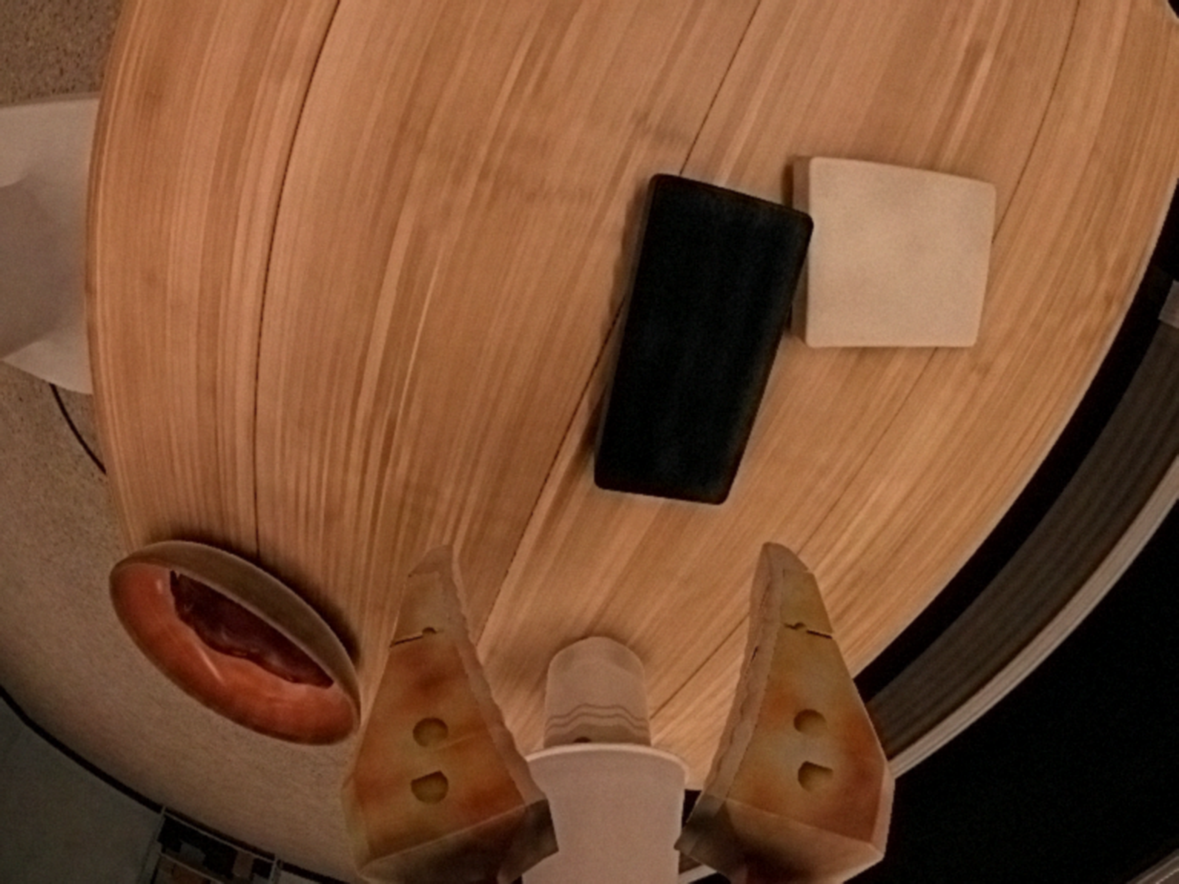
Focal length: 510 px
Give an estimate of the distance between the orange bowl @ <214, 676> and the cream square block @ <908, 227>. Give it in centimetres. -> 54.6 cm
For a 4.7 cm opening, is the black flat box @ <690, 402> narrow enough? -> No
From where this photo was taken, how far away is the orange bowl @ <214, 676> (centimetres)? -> 31.9 cm
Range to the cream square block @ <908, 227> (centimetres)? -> 16.6 cm
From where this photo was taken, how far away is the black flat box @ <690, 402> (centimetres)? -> 19.9 cm
